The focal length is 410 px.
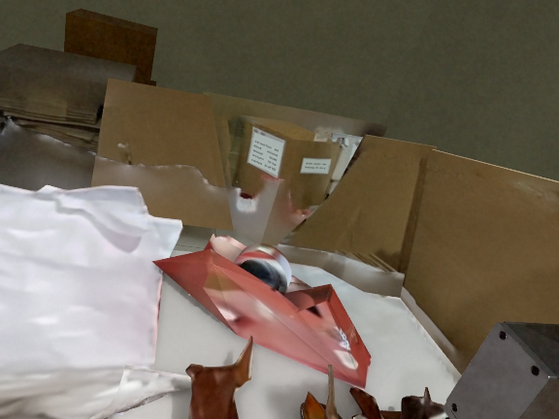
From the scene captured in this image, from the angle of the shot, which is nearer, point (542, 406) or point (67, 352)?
point (542, 406)

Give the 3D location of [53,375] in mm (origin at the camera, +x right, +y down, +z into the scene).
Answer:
(-221, 163, 392)

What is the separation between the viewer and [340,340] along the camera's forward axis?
52.3 centimetres

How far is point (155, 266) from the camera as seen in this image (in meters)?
0.60

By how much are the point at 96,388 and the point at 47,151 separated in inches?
74.93

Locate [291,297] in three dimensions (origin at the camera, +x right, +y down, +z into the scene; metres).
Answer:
(0.016, 0.121, 0.570)

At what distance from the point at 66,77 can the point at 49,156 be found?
411 millimetres

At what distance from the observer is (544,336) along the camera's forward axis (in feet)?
0.88

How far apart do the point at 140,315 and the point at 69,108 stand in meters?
1.74

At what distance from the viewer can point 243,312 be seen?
0.53 m

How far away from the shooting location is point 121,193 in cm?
74.2

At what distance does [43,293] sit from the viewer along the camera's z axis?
477 mm

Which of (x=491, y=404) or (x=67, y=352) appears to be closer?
(x=491, y=404)

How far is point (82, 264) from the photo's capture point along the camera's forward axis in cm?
54.8

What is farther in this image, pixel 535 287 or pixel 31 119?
pixel 31 119

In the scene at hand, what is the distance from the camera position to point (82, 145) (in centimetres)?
200.0

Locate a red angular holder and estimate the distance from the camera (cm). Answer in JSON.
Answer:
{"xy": [219, 273], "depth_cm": 52.5}

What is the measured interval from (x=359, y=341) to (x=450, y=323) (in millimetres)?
252
